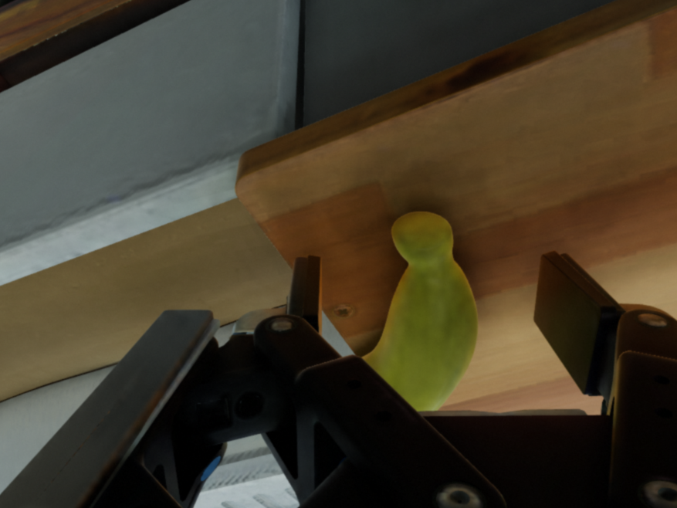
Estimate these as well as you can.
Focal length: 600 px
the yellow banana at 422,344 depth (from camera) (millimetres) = 165
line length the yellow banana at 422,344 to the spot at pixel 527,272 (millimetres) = 46
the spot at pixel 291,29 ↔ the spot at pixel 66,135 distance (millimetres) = 97
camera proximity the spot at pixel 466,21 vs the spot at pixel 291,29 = spot at pixel 466,21
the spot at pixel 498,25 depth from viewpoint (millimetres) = 180
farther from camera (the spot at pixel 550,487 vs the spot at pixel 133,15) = spot at pixel 133,15
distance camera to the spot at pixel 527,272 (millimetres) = 187
